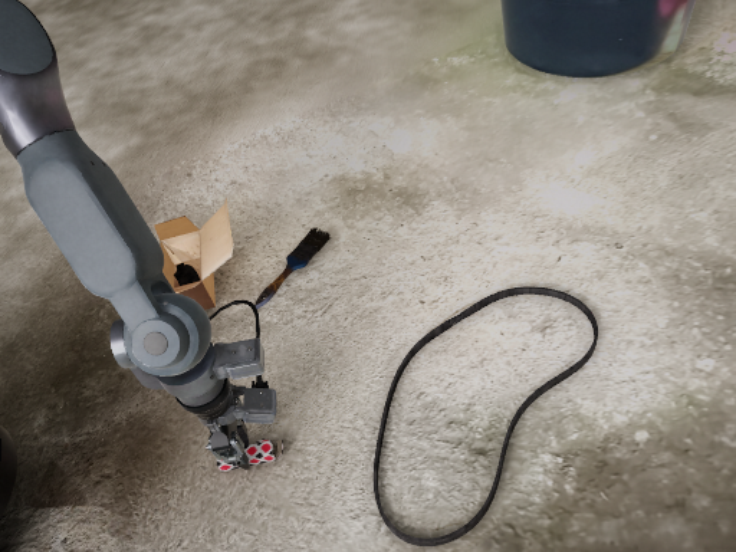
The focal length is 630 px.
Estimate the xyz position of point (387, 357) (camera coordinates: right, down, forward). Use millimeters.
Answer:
(32, 133, 1035)

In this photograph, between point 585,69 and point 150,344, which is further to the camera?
point 585,69

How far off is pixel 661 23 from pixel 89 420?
4.618 ft

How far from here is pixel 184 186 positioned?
4.766ft

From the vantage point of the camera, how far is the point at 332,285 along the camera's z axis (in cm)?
116.4

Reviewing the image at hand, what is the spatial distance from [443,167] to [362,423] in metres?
0.621

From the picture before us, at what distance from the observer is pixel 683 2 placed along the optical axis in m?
1.377

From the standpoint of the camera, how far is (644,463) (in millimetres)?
848

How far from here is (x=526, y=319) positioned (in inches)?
40.94

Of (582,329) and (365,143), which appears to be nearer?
(582,329)

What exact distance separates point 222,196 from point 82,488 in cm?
67.7

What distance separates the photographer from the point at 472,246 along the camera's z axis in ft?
3.849

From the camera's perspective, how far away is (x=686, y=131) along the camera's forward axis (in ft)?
4.250

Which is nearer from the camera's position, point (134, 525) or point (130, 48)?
point (134, 525)

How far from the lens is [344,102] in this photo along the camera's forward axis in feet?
5.195

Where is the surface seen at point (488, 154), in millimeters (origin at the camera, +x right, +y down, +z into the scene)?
(257, -261, 1350)

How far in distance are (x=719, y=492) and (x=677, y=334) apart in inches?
9.96
